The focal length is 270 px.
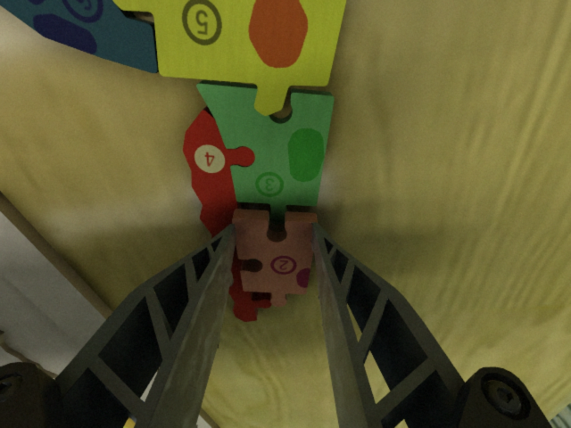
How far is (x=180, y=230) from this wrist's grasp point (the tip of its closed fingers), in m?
0.045

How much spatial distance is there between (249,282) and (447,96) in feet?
0.321

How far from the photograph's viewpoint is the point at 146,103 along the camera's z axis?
90 mm

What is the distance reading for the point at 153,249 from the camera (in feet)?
0.416

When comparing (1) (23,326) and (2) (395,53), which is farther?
(1) (23,326)

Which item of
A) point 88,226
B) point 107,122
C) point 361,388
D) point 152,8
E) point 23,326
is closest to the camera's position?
point 361,388

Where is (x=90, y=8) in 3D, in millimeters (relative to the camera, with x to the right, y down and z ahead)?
(-50, -53, 71)

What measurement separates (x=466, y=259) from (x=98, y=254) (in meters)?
0.173

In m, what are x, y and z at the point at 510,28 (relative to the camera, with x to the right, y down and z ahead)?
(0.064, -0.053, 0.078)

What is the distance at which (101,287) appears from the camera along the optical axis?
0.142 m

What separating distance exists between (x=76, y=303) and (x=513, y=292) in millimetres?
226

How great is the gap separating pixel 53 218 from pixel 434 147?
0.511ft

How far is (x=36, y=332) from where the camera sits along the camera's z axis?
161 mm

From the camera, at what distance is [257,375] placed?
0.642 feet

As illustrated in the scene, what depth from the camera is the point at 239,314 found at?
5.68 inches

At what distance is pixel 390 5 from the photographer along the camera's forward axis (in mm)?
75

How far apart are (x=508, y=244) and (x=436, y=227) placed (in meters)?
0.037

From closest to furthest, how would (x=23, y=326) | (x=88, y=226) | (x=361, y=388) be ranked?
(x=361, y=388) < (x=88, y=226) < (x=23, y=326)

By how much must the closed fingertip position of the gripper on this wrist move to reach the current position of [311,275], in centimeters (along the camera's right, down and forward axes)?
(1.7, 2.1, 3.2)

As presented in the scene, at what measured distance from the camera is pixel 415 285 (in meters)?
0.140

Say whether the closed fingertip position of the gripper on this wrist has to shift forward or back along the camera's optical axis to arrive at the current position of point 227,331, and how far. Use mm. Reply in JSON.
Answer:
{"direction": "forward", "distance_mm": 60}

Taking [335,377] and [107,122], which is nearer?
[335,377]

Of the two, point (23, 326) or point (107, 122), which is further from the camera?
point (23, 326)

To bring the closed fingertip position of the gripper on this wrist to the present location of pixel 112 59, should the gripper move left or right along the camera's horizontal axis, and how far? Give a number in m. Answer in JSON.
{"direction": "left", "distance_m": 0.045}

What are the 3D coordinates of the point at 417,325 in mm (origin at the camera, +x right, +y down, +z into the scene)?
(26, 22, 55)

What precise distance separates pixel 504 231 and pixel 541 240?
0.063 feet

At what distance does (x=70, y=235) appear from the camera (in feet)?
0.402
